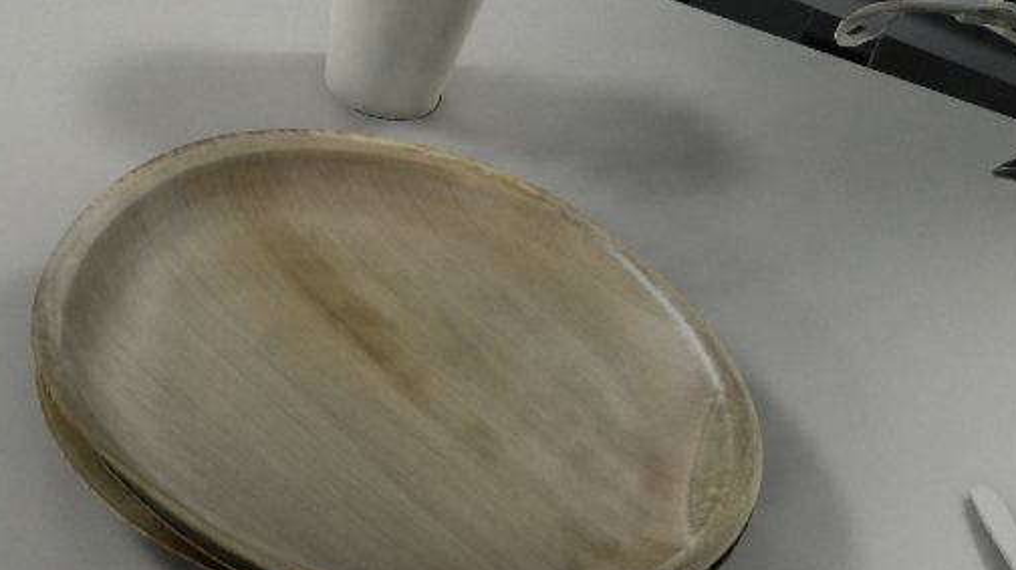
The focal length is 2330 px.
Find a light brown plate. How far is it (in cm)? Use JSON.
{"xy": [418, 401], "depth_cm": 84.9}
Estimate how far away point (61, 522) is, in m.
0.793
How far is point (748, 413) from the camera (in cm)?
85.1
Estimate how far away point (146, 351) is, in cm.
83.7
